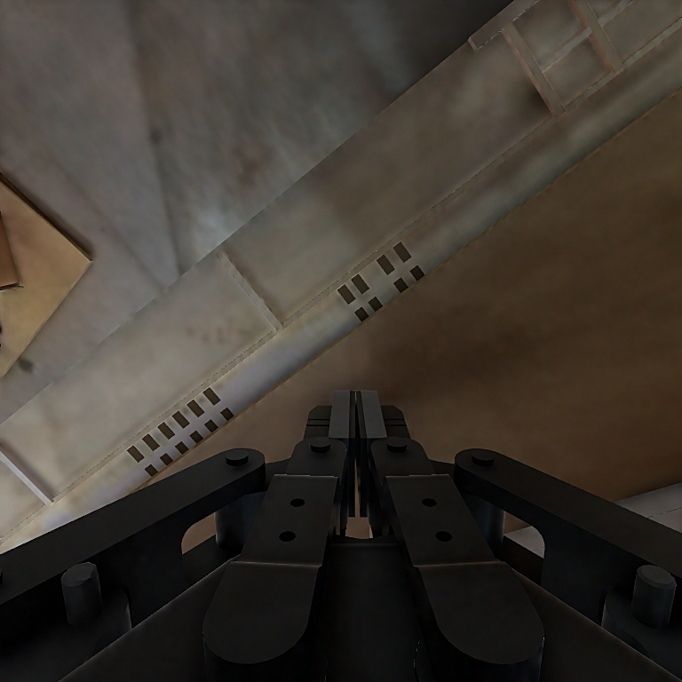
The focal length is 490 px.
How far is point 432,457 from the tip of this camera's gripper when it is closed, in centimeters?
4.2

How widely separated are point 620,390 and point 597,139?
84 mm

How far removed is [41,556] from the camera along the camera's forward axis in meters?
0.078

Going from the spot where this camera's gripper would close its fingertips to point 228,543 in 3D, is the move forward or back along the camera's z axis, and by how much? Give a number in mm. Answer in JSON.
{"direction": "back", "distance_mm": 46}

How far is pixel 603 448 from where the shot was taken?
0.177 m

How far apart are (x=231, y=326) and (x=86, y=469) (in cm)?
8.3

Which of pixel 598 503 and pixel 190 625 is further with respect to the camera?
pixel 598 503

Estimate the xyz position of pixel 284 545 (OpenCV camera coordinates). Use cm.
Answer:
(-0.8, 3.0, 7.3)

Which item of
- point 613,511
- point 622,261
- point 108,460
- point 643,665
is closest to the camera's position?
point 643,665

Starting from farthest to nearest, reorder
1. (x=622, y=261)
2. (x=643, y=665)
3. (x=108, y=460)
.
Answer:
1. (x=108, y=460)
2. (x=622, y=261)
3. (x=643, y=665)

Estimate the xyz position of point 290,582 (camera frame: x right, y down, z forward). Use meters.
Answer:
(-0.006, 0.030, 0.062)

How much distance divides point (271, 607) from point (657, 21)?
0.190 metres

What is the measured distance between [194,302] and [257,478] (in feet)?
0.292

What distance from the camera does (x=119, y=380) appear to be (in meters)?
0.183

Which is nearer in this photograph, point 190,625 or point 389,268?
point 190,625

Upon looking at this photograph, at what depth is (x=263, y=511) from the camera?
3.19 inches

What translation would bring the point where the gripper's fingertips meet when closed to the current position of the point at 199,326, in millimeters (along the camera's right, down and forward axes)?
(-55, -32, 25)

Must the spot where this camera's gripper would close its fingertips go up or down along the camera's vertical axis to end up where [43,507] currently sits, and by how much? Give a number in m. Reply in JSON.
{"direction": "down", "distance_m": 0.039}

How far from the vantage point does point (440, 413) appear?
175 mm

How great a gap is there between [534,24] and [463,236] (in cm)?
6.6

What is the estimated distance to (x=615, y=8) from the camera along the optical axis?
0.485ft

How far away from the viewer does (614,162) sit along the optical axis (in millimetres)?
154

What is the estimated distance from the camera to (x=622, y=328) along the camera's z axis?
16.6cm

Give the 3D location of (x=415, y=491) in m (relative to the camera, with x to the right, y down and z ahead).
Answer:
(0.013, 0.026, 0.087)

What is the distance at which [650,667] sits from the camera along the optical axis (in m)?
0.060

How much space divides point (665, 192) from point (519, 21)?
0.229 feet

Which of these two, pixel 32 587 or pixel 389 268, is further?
pixel 389 268
